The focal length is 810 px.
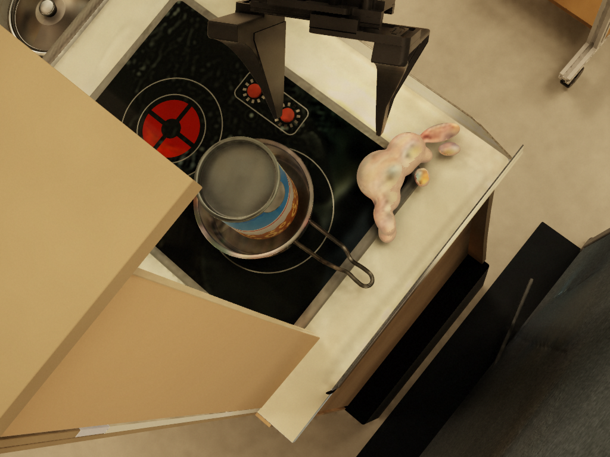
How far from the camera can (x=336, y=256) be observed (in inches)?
25.48

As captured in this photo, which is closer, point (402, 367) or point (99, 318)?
point (99, 318)

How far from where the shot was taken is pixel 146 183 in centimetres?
22.5

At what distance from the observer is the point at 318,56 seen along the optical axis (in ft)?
2.253

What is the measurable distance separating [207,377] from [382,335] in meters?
0.469

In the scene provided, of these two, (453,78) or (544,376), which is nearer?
(544,376)

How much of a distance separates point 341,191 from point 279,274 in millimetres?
84

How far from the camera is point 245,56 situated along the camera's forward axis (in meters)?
0.534

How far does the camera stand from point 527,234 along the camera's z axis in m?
1.297

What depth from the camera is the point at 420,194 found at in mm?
649

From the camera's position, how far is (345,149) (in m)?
0.663

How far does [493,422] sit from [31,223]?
71.2 centimetres

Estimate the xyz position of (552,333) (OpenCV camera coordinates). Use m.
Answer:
(0.284, 0.120, 0.925)

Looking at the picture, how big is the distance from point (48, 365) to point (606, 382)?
0.434 meters

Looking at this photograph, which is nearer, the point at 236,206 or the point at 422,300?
the point at 236,206

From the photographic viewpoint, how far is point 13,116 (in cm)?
23.6

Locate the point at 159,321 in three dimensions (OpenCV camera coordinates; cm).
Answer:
(-5.5, 3.5, 30.8)
